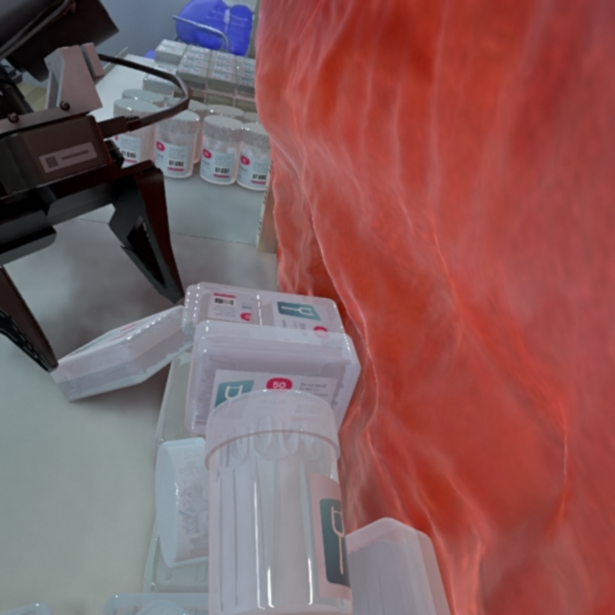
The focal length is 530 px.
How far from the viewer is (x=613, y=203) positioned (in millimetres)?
65

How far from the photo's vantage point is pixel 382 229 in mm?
196

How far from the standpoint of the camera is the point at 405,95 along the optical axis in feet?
0.440

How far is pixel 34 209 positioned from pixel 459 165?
272 mm

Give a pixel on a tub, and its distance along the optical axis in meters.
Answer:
(212,159), 0.671 meters

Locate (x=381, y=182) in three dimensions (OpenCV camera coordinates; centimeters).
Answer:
(2.5, -4.3, 17.8)

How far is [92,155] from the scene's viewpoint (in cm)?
24.3

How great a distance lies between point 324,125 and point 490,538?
6.19 inches

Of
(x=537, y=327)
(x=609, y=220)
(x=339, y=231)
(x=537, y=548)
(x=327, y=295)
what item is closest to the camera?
(x=609, y=220)

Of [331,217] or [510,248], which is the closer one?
[510,248]

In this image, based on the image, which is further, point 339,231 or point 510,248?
point 339,231

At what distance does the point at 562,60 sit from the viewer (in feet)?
0.246

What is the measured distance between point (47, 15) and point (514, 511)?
316 millimetres

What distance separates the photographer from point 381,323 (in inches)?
8.54

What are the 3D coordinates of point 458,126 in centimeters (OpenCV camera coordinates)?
(3.3, -3.9, 11.3)

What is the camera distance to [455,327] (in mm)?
176

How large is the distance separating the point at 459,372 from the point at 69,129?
197mm

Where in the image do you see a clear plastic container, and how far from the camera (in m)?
(225,420), 0.197 m

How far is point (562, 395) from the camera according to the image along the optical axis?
9.5 cm

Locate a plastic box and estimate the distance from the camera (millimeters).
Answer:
(87, 365), 302 millimeters
